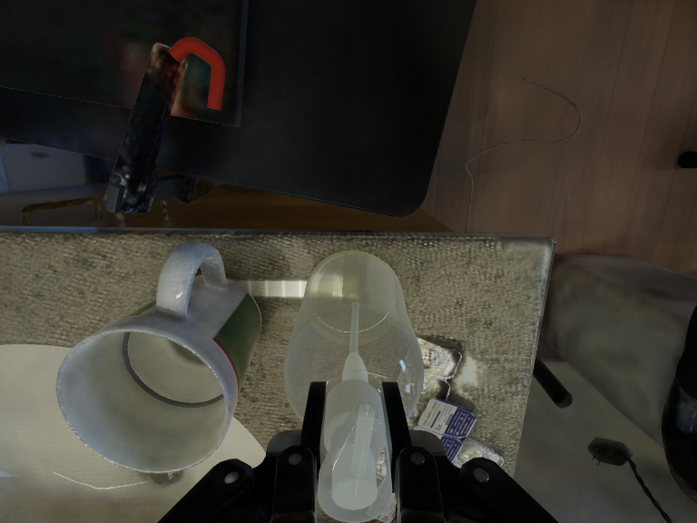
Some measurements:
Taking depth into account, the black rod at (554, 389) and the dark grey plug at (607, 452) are 8.1in apart.
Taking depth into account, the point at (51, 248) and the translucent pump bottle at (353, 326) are 10.4in apart.
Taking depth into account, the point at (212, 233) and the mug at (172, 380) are 4.4in apart.
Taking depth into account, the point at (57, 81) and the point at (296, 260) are 7.7in apart.
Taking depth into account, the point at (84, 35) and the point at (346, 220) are 12.5in apart.
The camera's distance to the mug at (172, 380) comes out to 10.2in.
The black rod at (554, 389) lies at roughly 34.0in from the camera.
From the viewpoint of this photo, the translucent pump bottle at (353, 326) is 6.4in away.
